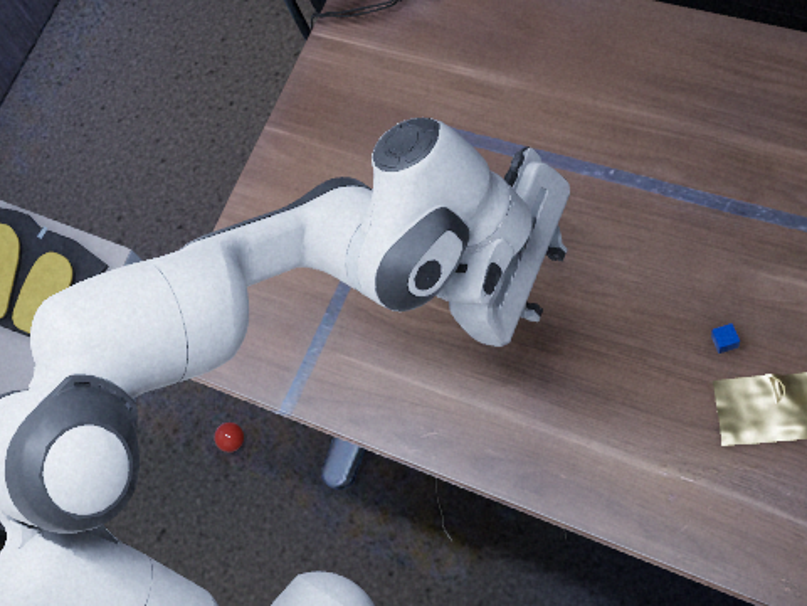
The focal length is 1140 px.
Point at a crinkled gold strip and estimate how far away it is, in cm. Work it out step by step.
Pixel: (762, 425)
Edge pixels: (774, 373), (779, 440)
Size in pixels = √((779 − 774)² + (440 − 373)²) = 67 px
Physical size ≈ 8.1 cm
Depth = focal length × physical size / size in pixels = 1140 × 8.1 / 67 = 137.8 cm
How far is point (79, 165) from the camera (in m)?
2.850
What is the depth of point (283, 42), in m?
2.815
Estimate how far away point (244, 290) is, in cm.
100.3
